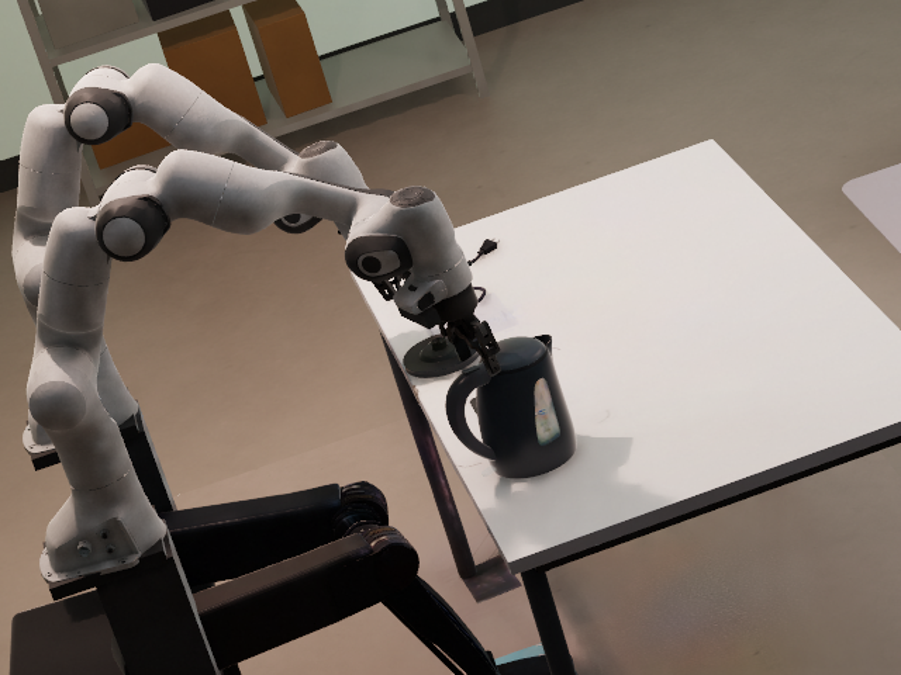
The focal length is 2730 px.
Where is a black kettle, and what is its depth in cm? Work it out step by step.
Pixel: (544, 426)
Opposite edges: (450, 425), (564, 396)
Apparent size = √((564 − 450)² + (425 − 396)²) = 118 px
Real size ≈ 19.9 cm
Distance from the camera = focal length × real size ÷ apparent size = 2730 × 19.9 ÷ 118 = 460.4 cm
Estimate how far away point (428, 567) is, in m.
5.865
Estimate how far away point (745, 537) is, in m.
5.633
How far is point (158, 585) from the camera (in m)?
4.650
